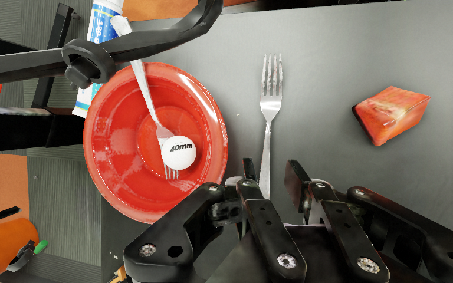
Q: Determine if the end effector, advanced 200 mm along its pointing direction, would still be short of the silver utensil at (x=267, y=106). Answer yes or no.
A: No
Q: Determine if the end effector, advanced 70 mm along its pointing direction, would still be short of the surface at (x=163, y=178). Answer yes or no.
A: Yes
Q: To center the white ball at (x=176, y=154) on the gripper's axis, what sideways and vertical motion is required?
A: Left: 87 mm and down: 15 mm
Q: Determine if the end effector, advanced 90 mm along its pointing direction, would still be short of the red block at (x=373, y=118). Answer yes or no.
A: No
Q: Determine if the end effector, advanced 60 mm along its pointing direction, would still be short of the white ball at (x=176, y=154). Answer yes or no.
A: Yes
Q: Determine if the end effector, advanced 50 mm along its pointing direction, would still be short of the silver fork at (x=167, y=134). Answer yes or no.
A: Yes
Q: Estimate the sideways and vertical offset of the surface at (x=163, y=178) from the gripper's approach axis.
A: Left: 115 mm and down: 64 mm
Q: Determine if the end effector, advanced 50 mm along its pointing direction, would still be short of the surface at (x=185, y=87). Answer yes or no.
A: Yes
